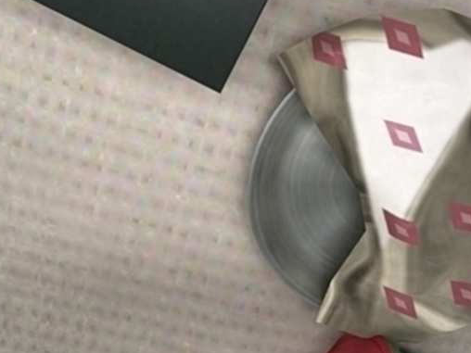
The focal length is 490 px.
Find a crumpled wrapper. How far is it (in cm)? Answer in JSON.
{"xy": [380, 90], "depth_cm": 18.9}
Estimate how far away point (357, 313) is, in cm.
23.7
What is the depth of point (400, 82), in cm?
18.6
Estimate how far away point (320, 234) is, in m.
0.247
